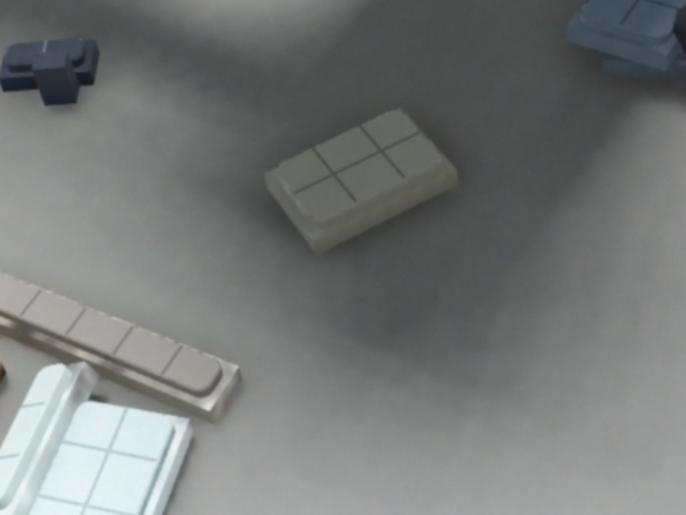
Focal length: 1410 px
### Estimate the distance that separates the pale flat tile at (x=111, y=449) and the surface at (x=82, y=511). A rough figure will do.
1 cm

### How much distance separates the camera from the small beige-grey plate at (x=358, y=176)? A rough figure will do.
20 cm

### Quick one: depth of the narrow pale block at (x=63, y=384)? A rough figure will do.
18 cm

